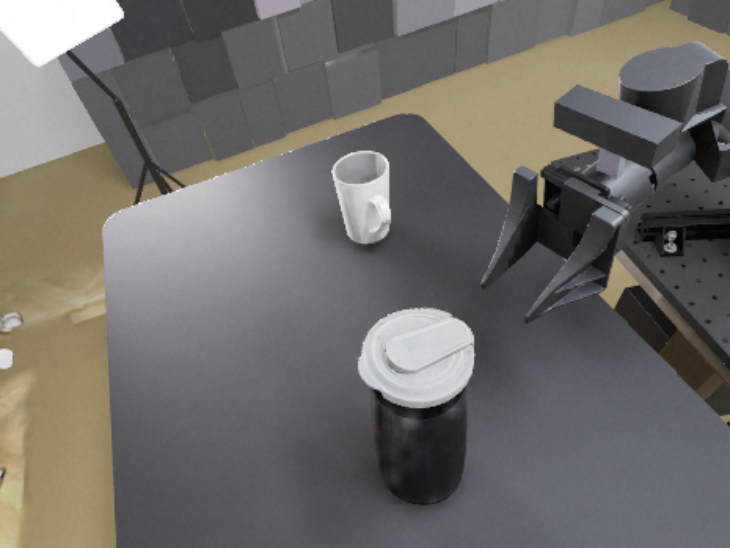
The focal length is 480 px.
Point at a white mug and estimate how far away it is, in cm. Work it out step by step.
Position in the image: (361, 217)
Endpoints: (360, 151), (363, 243)
Size in the image = √((363 - 360)² + (243 - 151)²) = 92 px
Physical size ≈ 14.3 cm
Depth = focal length · physical size / size in the image = 480 · 14.3 / 92 = 74.6 cm
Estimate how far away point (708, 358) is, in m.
0.608
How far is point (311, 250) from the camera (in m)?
0.810
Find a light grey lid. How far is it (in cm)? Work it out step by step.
Position in the image: (426, 369)
Endpoints: (359, 358), (473, 358)
Size in the image = 473 - 359 = 114 px
Physical size ≈ 8.7 cm
Depth = focal length · physical size / size in the image = 480 · 8.7 / 114 = 36.6 cm
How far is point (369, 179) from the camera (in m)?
0.777
